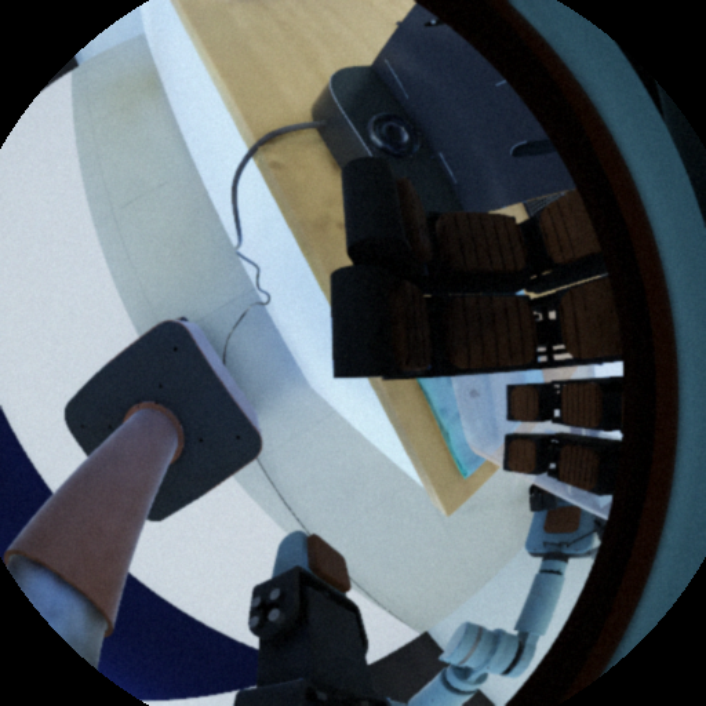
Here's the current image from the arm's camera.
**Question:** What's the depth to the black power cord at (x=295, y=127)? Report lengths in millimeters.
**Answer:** 178mm

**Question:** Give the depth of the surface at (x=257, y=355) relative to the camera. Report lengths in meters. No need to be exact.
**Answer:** 0.99m

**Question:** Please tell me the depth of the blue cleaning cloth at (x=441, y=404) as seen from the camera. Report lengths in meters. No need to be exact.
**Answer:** 0.28m

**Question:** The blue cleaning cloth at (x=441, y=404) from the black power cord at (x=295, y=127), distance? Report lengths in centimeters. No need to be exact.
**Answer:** 29cm

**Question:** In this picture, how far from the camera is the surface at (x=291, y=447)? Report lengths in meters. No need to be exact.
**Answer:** 1.07m

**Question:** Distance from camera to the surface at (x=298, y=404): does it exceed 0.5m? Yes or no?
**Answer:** Yes

